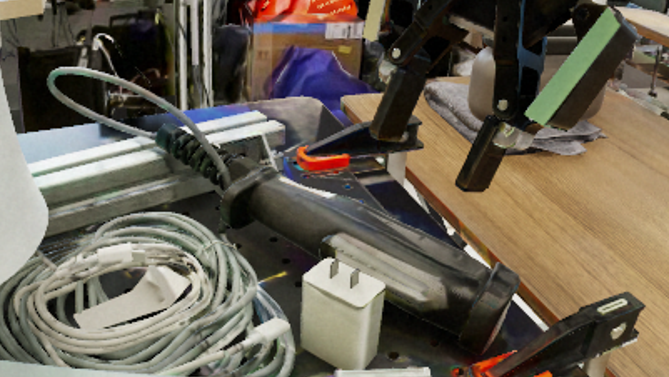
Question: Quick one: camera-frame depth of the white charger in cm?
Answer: 30.7 centimetres

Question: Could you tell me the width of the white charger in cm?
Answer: 4.0 centimetres

